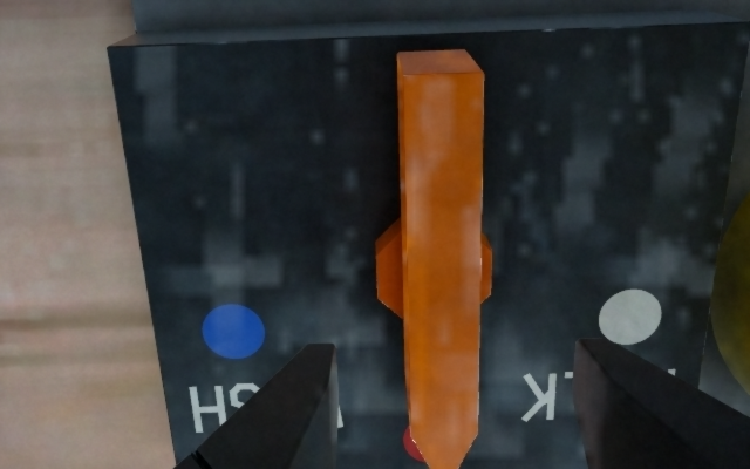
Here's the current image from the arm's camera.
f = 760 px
**in gripper frame, up/down to the surface at x=1, y=436?**
down: 0.069 m

**Does the surface at x=134, y=176 sit on the left-hand side of the gripper in this picture?**
yep

**Looking at the wrist camera feed, what's the up/down separation between the surface at x=134, y=176 and the gripper's pointing line?**
up: 0.018 m

**How far is it, along the gripper's heading, from the fingertips to the surface at x=134, y=176?**
roughly 0.042 m

**In 3D, how far are the fingertips from the surface at x=124, y=244?**
roughly 0.108 m

